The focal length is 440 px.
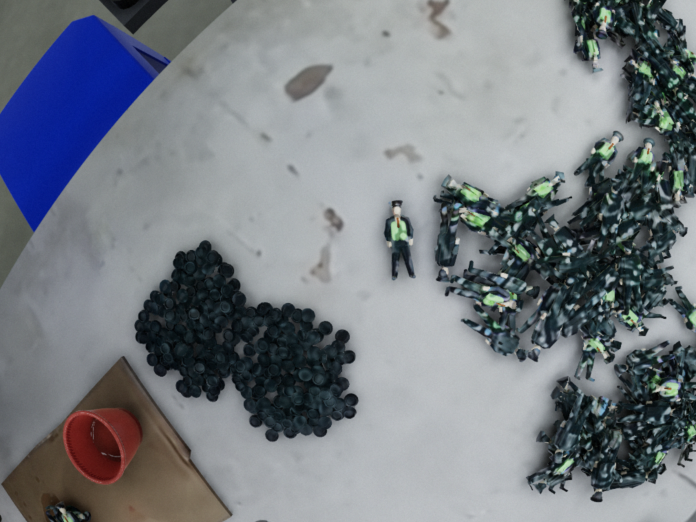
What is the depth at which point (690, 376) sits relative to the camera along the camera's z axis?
17.5 cm

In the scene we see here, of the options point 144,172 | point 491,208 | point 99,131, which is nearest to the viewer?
point 491,208

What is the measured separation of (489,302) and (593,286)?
0.051 metres

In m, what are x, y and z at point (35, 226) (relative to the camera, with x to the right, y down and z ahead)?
(-0.446, -0.049, 0.519)

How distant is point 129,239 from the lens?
0.212 meters

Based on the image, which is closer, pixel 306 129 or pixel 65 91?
pixel 306 129

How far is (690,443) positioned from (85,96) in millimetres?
736

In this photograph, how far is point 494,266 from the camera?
197 mm

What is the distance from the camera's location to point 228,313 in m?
0.203

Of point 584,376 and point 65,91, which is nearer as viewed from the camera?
point 584,376

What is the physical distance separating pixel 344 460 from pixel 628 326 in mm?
157

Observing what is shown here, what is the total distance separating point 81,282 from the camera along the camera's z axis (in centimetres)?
21.4

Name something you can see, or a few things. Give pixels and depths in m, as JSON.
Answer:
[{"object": "heap doll", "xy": [639, 363], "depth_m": 0.183}]

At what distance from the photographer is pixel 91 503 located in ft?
0.689

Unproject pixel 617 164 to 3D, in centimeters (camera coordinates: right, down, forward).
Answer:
(13.7, -5.0, 19.3)

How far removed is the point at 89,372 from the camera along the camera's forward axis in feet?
0.700

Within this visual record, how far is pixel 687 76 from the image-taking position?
0.592ft

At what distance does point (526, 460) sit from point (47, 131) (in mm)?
682
